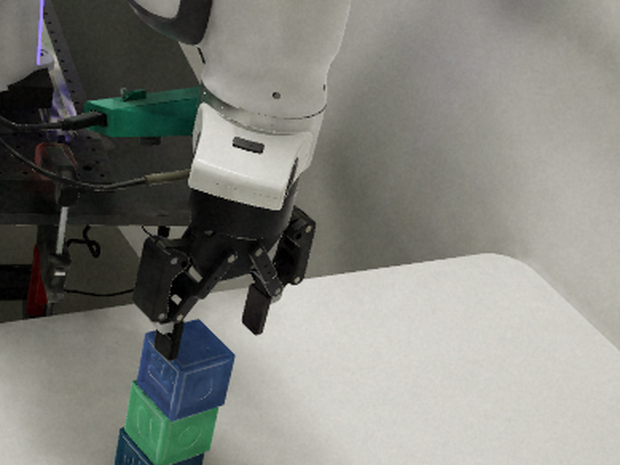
(1) Estimate the camera's range to pixel x=201, y=443. I need it in feet. No need to be exact. Don't use digits.
Solution: Four feet
(2) Estimate the camera's range to pixel x=571, y=236. I need it in feet. No need to be exact. Don't use digits.
Solution: Five feet
(3) Estimate the camera's range to pixel x=521, y=317. I need it in feet. No need to be exact. Don't use digits.
Solution: Five feet
(4) Estimate the camera's range to pixel x=107, y=7. I need it in feet. No need to be exact. Don't use digits.
Solution: Six feet
(5) Estimate the camera's range to pixel x=517, y=148. I need it in feet. No need to be exact. Don't use digits.
Solution: Five feet
(6) Estimate the camera's range to pixel x=442, y=298. I need it in feet. No need to be exact. Don't use digits.
Solution: Five feet
(7) Camera distance of pixel x=244, y=104? I need it in feet. No need to be exact. Don't use digits.
Solution: Three feet
